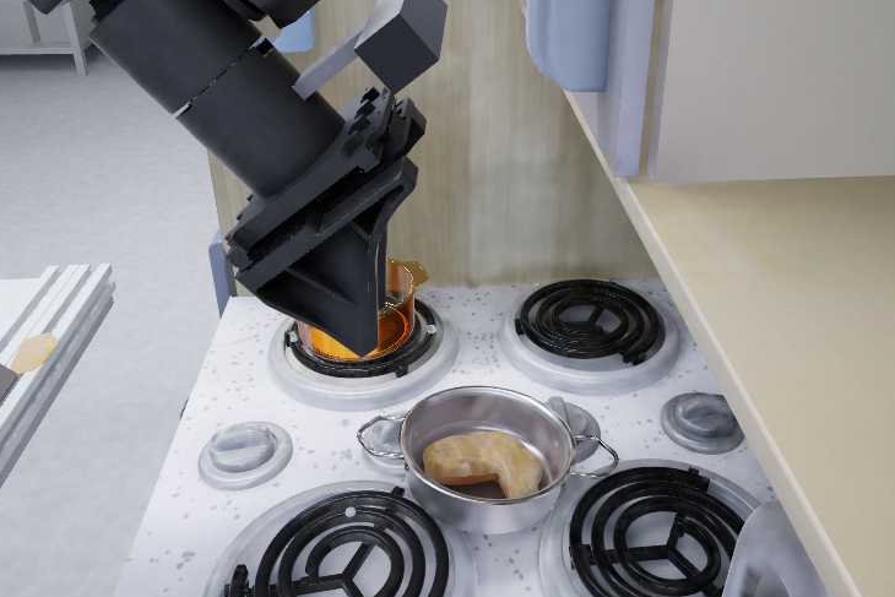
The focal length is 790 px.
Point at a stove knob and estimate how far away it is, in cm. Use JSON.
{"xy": [255, 438], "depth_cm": 46.4}
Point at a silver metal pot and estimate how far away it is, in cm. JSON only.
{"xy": [482, 402], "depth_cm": 48.4}
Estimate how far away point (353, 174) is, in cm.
38.1
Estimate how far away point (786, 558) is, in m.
0.192
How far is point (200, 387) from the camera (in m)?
0.529
